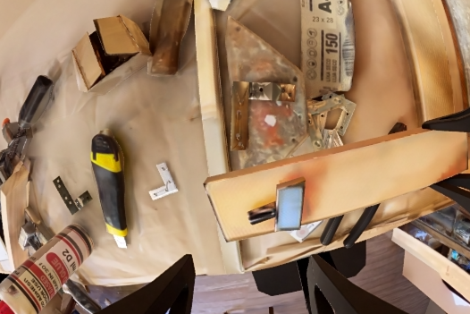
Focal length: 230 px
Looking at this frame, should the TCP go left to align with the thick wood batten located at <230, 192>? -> yep
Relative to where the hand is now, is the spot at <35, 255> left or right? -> left
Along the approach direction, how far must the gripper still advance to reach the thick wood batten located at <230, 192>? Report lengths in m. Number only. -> 0.052
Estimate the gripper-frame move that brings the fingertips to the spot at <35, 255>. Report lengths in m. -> 0.291 to the left, 0.096 down, 0.060 forward
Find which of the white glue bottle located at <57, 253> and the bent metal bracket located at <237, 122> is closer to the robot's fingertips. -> bent metal bracket
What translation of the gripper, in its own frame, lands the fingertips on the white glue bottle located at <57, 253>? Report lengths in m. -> 0.269 to the left, 0.107 down, 0.084 forward
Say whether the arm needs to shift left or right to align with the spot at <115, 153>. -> left
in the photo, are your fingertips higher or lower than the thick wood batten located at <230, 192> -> lower
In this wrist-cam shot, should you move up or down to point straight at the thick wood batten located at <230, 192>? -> up
